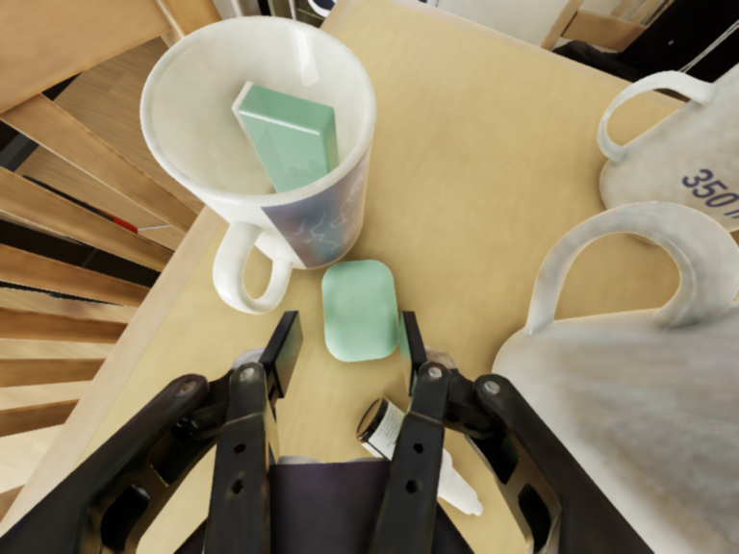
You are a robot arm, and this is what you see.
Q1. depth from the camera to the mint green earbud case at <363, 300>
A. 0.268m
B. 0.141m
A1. B

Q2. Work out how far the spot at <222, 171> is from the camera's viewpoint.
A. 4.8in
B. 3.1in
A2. A

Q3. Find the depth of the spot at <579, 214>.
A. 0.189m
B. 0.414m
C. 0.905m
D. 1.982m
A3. A

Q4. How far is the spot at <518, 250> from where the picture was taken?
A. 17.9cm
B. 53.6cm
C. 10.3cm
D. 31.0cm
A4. A

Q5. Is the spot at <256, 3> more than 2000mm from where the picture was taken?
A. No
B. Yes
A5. A

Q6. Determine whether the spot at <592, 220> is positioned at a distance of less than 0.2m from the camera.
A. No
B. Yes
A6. B

